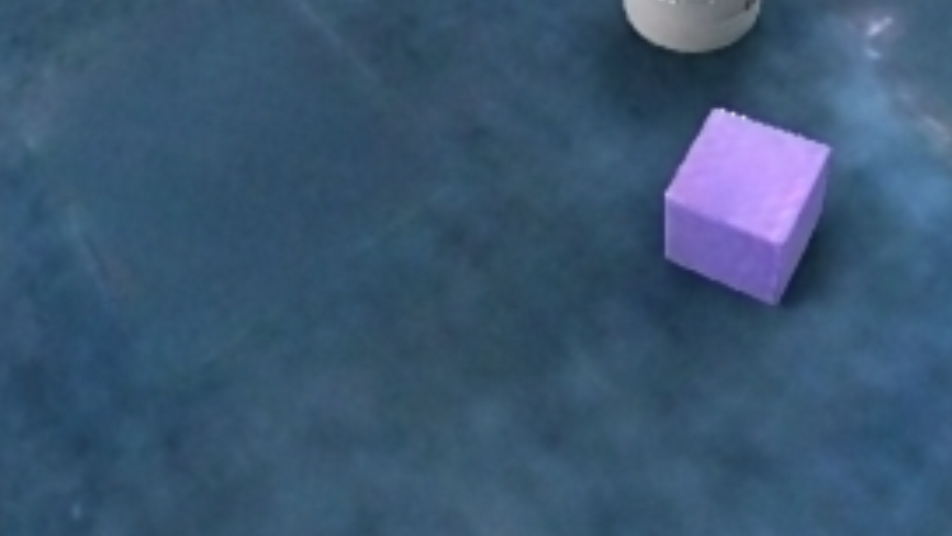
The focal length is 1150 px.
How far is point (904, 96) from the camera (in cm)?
36.6
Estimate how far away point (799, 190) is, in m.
0.311
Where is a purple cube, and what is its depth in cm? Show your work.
Pixel: (726, 183)
Edges: (710, 277), (774, 130)
Apparent size = sqrt((774 - 710)**2 + (277 - 130)**2) = 160 px
True size ~ 4.7 cm
Depth = focal length * true size / apparent size = 1150 * 4.7 / 160 = 33.8 cm
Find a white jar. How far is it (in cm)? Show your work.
Pixel: (708, 19)
Edges: (623, 4), (759, 7)
Apparent size = sqrt((759 - 623)**2 + (7 - 4)**2) = 136 px
True size ~ 4.6 cm
Depth = focal length * true size / apparent size = 1150 * 4.6 / 136 = 38.9 cm
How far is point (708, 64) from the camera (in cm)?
38.3
